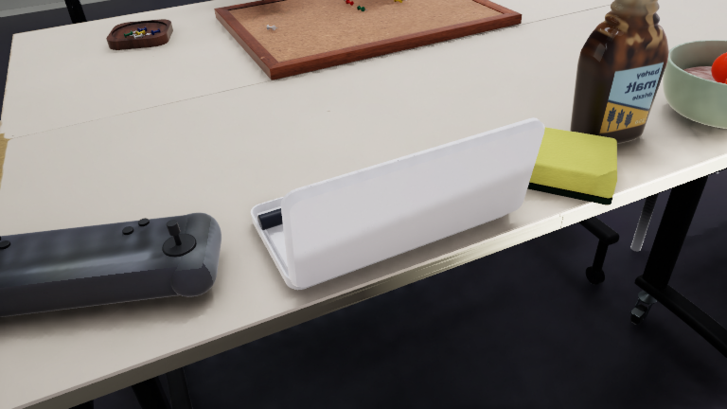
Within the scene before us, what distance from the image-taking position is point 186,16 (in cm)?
96.6

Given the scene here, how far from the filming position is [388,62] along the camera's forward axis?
761 mm

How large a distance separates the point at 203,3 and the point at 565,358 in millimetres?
1077

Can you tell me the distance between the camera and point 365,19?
869mm

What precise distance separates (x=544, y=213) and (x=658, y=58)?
0.183 meters

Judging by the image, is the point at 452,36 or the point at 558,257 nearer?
the point at 452,36

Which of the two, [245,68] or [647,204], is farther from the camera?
[647,204]

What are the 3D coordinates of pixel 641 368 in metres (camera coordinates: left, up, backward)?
(-0.622, -0.368, -1.261)

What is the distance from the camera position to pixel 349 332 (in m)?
1.383

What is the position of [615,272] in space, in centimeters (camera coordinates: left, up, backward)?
(-67.6, -18.1, -151.1)

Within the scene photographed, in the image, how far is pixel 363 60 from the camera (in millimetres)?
774

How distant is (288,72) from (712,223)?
146.9 centimetres

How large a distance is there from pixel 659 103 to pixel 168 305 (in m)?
0.551

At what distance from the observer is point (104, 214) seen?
0.506 metres

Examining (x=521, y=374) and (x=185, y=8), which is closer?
(x=185, y=8)

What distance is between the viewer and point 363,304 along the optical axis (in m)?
1.458

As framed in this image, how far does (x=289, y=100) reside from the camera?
0.679 meters
